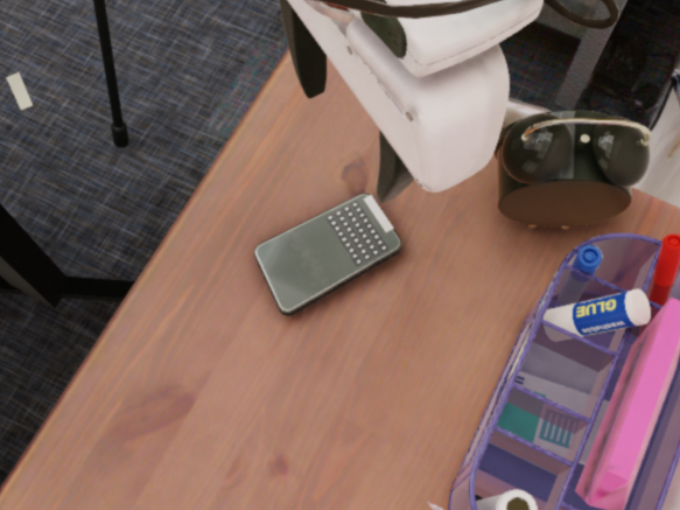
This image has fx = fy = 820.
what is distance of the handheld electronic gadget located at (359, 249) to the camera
60.8 cm
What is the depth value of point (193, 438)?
56.8 cm
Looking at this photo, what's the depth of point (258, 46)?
159.2 cm
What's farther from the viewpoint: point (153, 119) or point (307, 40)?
point (153, 119)
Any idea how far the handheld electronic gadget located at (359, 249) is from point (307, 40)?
16.9 cm
